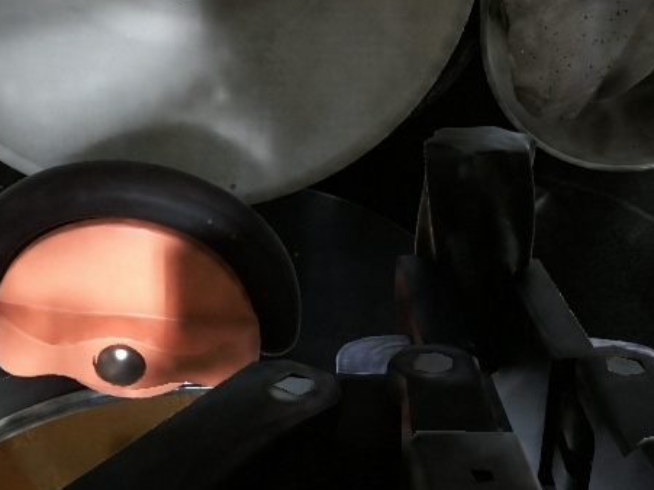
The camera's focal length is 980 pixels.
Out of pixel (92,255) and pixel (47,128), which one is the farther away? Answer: pixel (47,128)
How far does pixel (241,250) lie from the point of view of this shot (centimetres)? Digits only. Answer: 22.5
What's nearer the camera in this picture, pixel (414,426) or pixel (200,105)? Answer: pixel (414,426)
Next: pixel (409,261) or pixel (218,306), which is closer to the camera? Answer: pixel (409,261)
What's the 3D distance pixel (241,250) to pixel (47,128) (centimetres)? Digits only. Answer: 9.0
